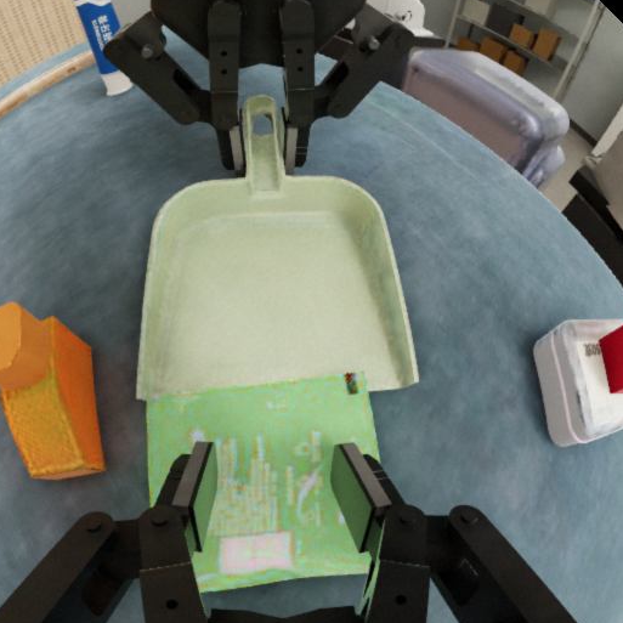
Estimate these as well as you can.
The Euclidean distance from the light brown rod at (23, 91) to the orange block at (62, 408) measures 20.6 inches.
Of the light green dustpan at (216, 251) and the orange block at (62, 408), nearest the camera position is the orange block.
The Euclidean distance from pixel (287, 249) to the white plastic case at (585, 381) measures 6.9 inches.
In this photo, of the light brown rod at (23, 91) and the white plastic case at (585, 381), the more distant one is the light brown rod.
The image puts pixel (268, 168) at a depth of 7.0 inches.
The camera is separated from pixel (47, 321) by 4.3 inches.
